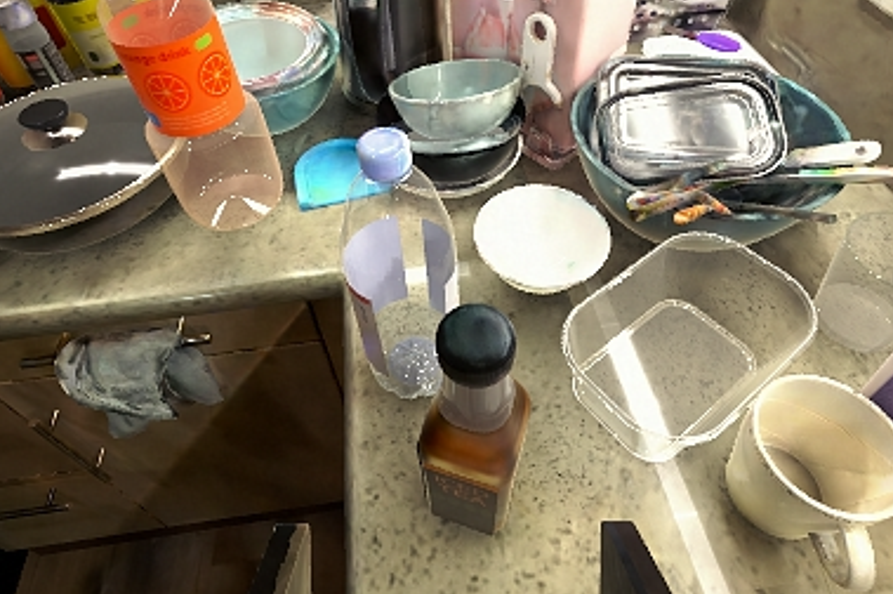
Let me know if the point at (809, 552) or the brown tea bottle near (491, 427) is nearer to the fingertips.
the brown tea bottle near (491, 427)

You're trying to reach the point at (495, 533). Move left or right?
right

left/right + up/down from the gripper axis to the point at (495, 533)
38 mm right / 172 mm down

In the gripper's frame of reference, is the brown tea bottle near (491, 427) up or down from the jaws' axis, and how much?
47 mm down

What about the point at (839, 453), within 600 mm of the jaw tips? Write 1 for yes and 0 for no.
1

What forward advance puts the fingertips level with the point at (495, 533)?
roughly 258 mm

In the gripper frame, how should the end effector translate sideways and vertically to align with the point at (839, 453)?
282 mm right / 107 mm down

